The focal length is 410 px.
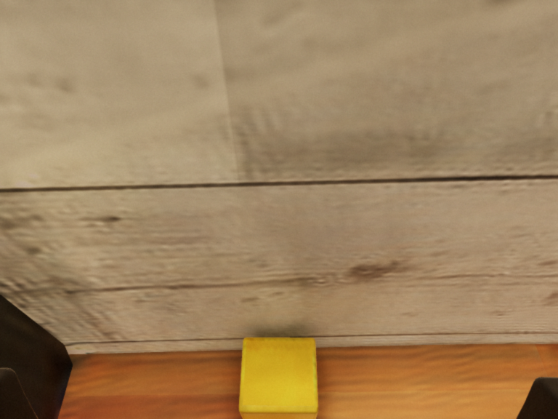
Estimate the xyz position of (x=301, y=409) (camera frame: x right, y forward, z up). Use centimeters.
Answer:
(0.8, 15.3, -7.4)

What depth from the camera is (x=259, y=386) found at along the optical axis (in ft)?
0.518

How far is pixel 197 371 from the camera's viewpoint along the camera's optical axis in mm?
190

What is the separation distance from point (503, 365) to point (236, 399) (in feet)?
0.403

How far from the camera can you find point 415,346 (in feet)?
0.643

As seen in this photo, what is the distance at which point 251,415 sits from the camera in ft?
0.518

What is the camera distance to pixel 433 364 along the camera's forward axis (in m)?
0.191

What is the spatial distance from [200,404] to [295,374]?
51 millimetres

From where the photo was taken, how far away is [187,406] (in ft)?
0.595

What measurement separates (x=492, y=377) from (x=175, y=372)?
14.4 cm

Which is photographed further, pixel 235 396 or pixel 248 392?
pixel 235 396

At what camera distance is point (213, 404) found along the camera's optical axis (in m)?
0.182

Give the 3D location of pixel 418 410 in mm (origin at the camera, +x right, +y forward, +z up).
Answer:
(61, 179, -87)

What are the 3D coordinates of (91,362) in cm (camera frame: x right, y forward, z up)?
(-8.7, 19.3, -7.1)

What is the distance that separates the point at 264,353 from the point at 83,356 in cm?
9.2

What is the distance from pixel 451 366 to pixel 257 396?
94 mm

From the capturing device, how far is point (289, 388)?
15.7 cm

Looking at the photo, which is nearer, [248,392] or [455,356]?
[248,392]

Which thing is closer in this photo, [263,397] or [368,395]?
[263,397]

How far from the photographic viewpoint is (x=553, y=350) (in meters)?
0.194

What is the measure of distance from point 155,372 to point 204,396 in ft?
0.084
